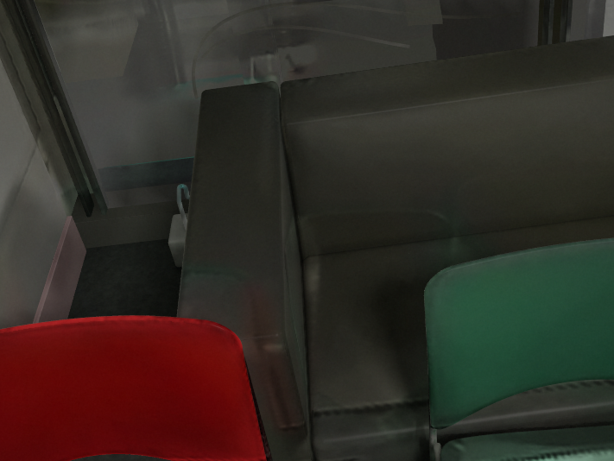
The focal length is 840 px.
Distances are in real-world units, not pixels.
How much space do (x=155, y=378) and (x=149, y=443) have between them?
13.8 centimetres

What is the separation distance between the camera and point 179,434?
4.076 ft

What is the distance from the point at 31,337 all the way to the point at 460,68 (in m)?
1.053

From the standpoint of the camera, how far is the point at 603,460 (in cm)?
125.8

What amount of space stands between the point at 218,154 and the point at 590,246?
0.769m

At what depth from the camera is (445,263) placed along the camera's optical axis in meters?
1.686

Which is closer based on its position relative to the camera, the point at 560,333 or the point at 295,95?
the point at 560,333

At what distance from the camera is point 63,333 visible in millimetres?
1170

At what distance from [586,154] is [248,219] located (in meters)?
0.741

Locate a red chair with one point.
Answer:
(213, 416)

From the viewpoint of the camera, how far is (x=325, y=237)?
1.766 metres

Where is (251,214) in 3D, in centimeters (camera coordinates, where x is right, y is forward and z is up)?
(-9.6, 147.2, 2.8)

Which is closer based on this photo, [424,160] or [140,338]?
[140,338]

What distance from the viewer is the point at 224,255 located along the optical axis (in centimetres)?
139.5

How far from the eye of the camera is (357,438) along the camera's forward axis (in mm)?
1399

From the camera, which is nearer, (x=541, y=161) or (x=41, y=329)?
(x=41, y=329)

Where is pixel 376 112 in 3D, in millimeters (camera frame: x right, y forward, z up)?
(143, 1704, 240)

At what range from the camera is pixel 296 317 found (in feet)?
4.908
